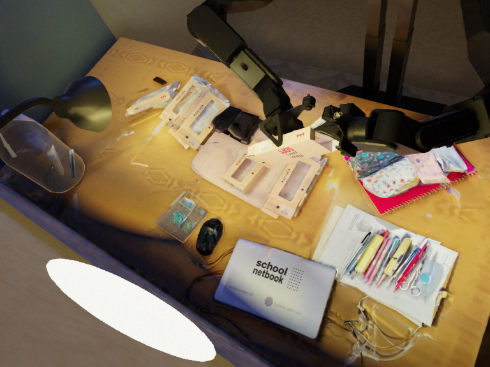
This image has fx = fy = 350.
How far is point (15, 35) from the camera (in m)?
1.687
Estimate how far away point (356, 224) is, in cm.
103.2
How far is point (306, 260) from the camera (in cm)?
100.0
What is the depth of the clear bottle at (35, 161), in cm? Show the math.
True size: about 17.8 cm
Opposite edges: (26, 177), (53, 134)
Apparent size = sqrt((53 - 26)^2 + (177 - 134)^2) = 51 px
Depth = focal length * true size / apparent size = 350 * 17.8 / 51 = 122.2 cm
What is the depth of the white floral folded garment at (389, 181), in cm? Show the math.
True size: about 12.8 cm
Opposite edges: (371, 190), (415, 169)
Apparent size = sqrt((415 - 371)^2 + (190 - 169)^2) = 49 px
Depth = focal length * true size / apparent size = 350 * 12.8 / 49 = 91.4 cm
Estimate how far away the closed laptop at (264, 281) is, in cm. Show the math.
True size: about 30.4 cm
Opposite edges: (225, 267), (326, 305)
Apparent size = sqrt((326 - 225)^2 + (305 - 267)^2) = 108 px
Depth = focal length * true size / apparent size = 350 * 30.4 / 108 = 98.5 cm
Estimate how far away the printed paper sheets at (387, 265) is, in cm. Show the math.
True size: about 21.5 cm
Opposite edges: (372, 298), (405, 229)
Apparent size = sqrt((405 - 372)^2 + (298 - 229)^2) = 76 px
Depth = focal length * true size / apparent size = 350 * 21.5 / 76 = 99.0 cm
